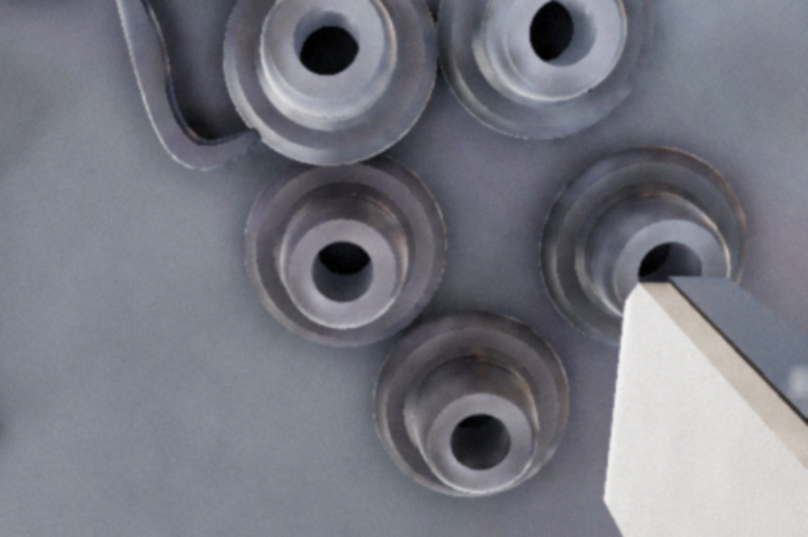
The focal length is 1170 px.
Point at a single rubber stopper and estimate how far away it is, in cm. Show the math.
Location: (282, 239)
Edge pixels: (245, 259), (446, 243)
Apparent size = sqrt((446 - 245)**2 + (259 - 243)**2) = 202 px
Real size ~ 3.3 cm
Distance = focal length * real size / apparent size = 1170 * 3.3 / 202 = 19.1 cm
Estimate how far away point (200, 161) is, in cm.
18.2
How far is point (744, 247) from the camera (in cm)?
18.8
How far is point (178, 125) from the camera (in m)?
0.180
